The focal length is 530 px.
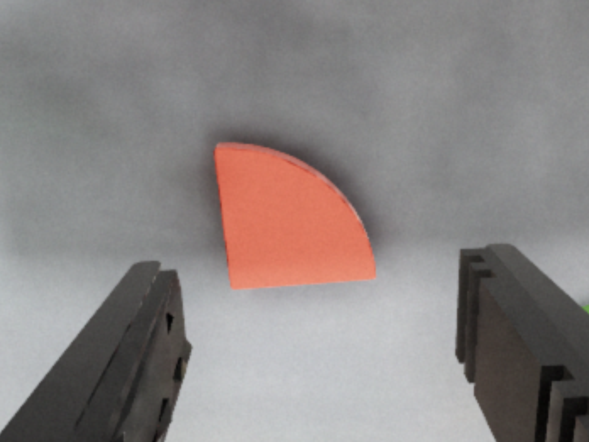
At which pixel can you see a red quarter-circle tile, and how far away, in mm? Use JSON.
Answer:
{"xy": [317, 232], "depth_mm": 93}

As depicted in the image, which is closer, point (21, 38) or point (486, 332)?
point (486, 332)

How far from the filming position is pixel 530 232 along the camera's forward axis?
98 millimetres

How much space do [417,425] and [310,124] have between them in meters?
0.067

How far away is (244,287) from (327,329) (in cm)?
2.0

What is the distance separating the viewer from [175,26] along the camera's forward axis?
0.278 ft

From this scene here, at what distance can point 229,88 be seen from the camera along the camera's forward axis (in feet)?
0.290

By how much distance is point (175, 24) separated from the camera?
8.5 cm

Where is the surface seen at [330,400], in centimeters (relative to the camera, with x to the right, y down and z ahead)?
(0.7, 3.6, 11.1)

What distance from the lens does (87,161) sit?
0.093m

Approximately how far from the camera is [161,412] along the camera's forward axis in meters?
0.061

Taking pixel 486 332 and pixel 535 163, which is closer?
pixel 486 332

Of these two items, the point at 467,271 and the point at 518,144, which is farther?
the point at 518,144

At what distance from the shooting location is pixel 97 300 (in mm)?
103

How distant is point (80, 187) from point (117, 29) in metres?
0.028

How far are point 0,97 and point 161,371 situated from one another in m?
0.058

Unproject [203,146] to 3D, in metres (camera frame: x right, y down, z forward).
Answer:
(-0.016, -0.013, 0.092)

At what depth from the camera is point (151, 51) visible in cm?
8.6
